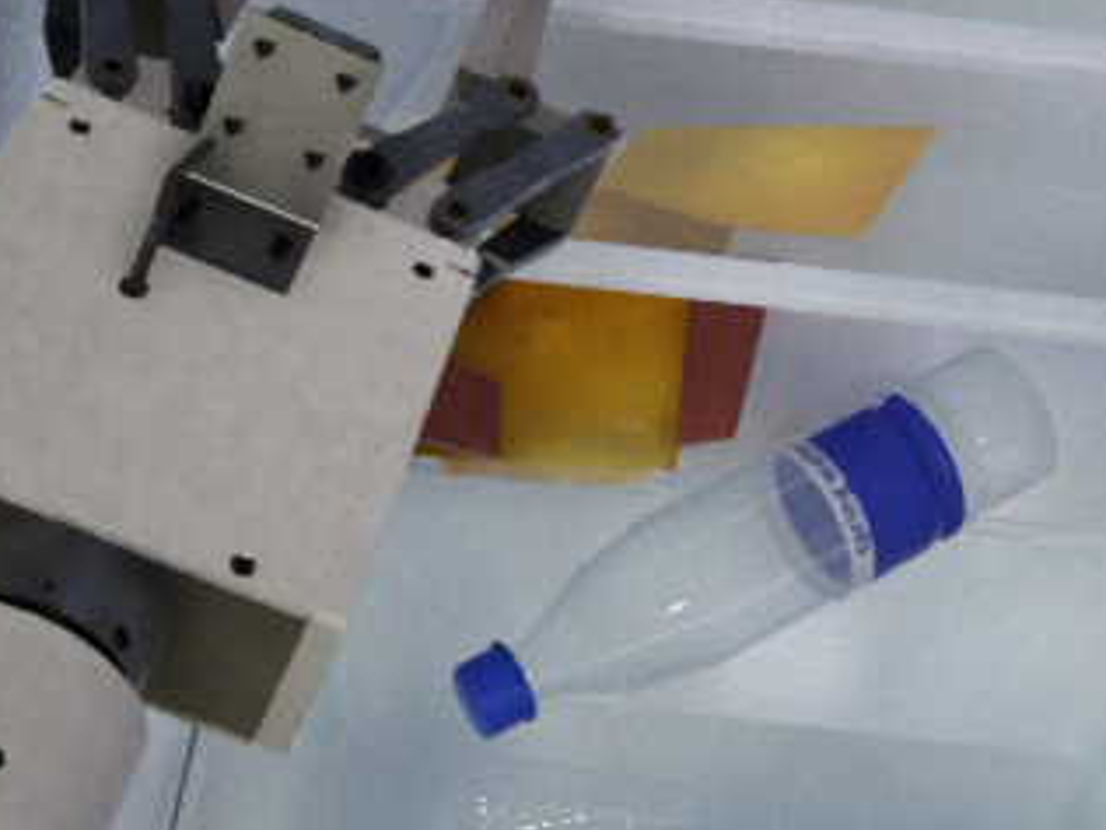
Please estimate the real-world length of the clear water bottle seen at (999, 429), taking its longest visible dimension. Answer in centimeters.
26.0

Does a 10 cm opening suffice to grasp the clear water bottle seen at (999, 429) across its width?
yep

